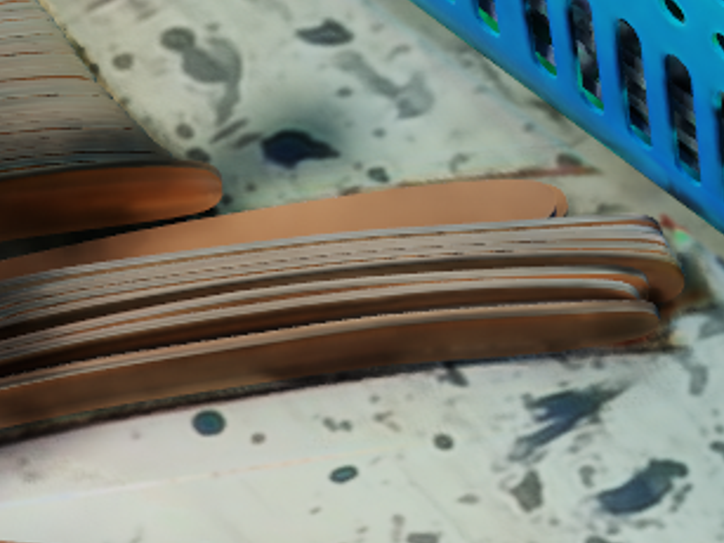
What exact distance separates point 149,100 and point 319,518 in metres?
0.152

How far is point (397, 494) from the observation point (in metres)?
0.864

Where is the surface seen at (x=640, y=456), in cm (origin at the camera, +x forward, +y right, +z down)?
(87.0, 6.7, 4.5)

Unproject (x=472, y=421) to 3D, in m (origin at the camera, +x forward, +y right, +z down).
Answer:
(0.880, 0.027, 0.037)

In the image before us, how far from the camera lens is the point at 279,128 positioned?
951mm

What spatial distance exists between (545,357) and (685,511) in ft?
0.194

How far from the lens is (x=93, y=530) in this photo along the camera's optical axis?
85.9cm

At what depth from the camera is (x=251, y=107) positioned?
957 mm

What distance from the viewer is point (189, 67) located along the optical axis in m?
0.968

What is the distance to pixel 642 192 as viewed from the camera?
932 millimetres

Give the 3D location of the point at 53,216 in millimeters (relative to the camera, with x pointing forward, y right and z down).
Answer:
(919, -79, -14)

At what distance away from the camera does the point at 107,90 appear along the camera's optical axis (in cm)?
96.3

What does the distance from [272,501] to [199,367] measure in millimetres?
39

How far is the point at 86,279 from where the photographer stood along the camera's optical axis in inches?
34.88

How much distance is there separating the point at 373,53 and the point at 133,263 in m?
0.116

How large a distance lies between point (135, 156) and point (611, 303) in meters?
0.129

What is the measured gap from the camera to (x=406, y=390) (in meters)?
0.887
